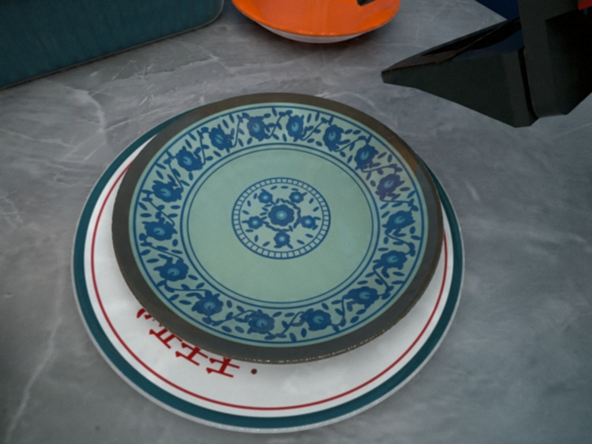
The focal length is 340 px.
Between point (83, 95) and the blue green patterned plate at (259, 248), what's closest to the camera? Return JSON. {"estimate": "blue green patterned plate at (259, 248)"}
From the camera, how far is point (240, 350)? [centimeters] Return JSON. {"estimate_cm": 11.6}
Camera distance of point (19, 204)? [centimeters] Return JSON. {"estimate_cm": 18.1}
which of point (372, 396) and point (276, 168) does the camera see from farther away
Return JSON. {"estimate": "point (276, 168)"}
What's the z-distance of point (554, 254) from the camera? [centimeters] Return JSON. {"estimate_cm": 18.2}
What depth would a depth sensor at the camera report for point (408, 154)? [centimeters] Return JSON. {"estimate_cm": 17.2}
